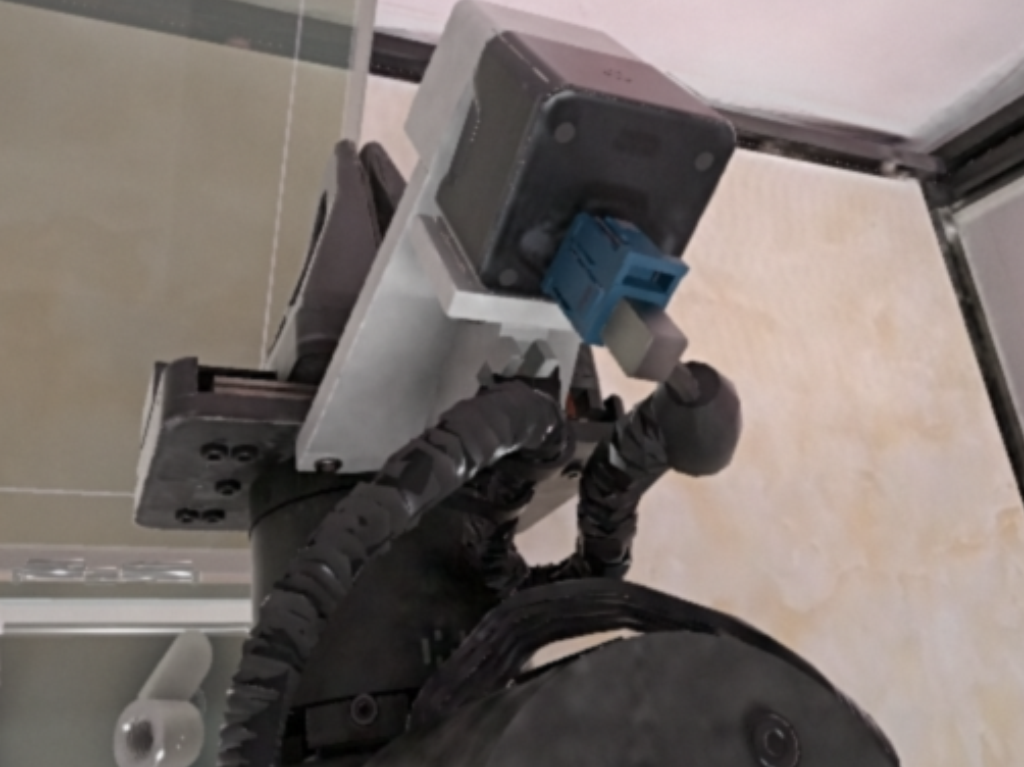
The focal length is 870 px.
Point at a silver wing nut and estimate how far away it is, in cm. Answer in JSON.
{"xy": [139, 737], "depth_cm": 23.8}
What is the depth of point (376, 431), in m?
0.16
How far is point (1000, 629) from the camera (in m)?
0.38
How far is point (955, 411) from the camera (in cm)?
41.9
